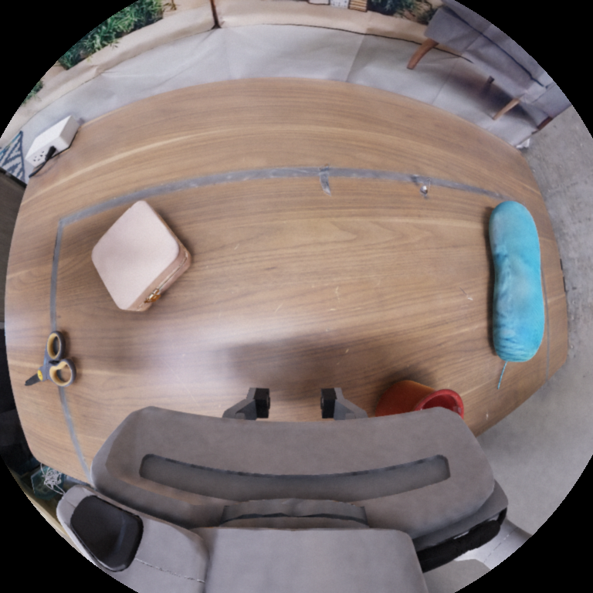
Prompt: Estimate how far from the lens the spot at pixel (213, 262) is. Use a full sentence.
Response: The estimated depth of the spot at pixel (213, 262) from the camera is 0.262 m.

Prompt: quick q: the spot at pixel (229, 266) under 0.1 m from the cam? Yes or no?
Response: No

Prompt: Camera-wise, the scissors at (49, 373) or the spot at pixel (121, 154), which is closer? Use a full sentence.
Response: Of the two, the scissors at (49, 373) and the spot at pixel (121, 154), the one nearest the camera is the scissors at (49, 373).

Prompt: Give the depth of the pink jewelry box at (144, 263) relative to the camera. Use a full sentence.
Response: The pink jewelry box at (144, 263) lies at roughly 0.206 m from the camera.

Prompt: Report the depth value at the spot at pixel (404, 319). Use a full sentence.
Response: The estimated depth of the spot at pixel (404, 319) from the camera is 0.284 m.

